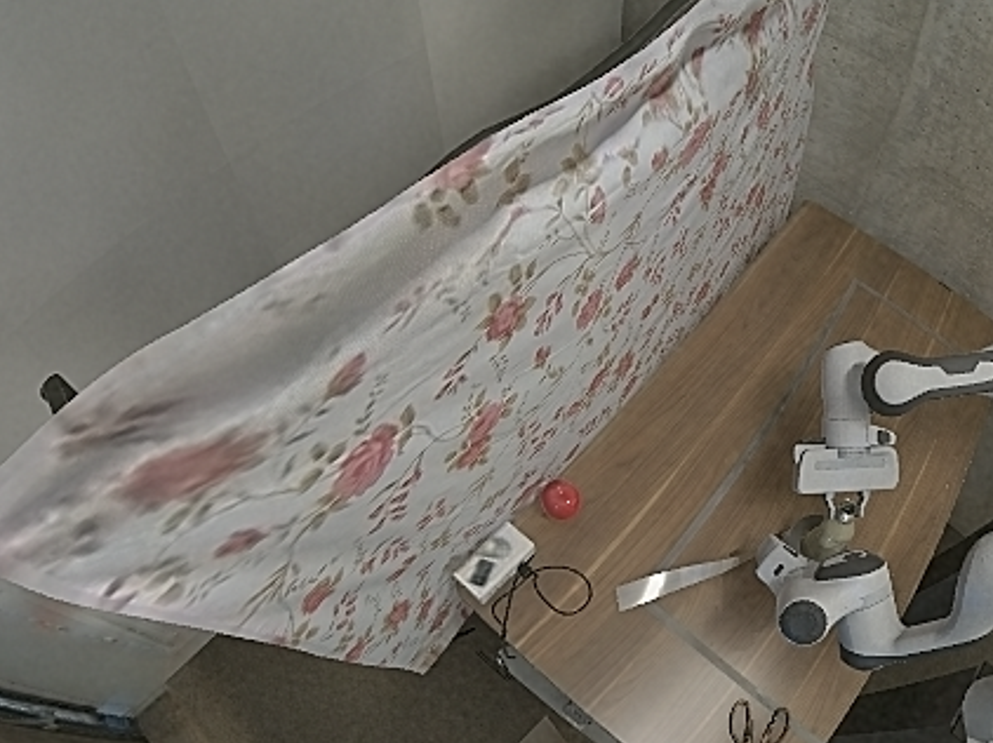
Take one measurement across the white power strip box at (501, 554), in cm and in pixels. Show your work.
Real span ≈ 14.2 cm
Edges: (467, 589), (523, 533)
Span in the image = √((523 − 467)² + (589 − 533)²) = 79 px
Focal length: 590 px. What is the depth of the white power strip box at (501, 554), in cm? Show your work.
Depth = focal length × real span ÷ span in the image = 590 × 14.2 ÷ 79 = 106.1 cm
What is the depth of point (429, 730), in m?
1.662
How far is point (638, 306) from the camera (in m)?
0.950
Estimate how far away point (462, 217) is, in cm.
45.1
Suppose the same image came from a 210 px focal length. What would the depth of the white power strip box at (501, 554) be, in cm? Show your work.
Depth = focal length × real span ÷ span in the image = 210 × 14.2 ÷ 79 = 37.7 cm
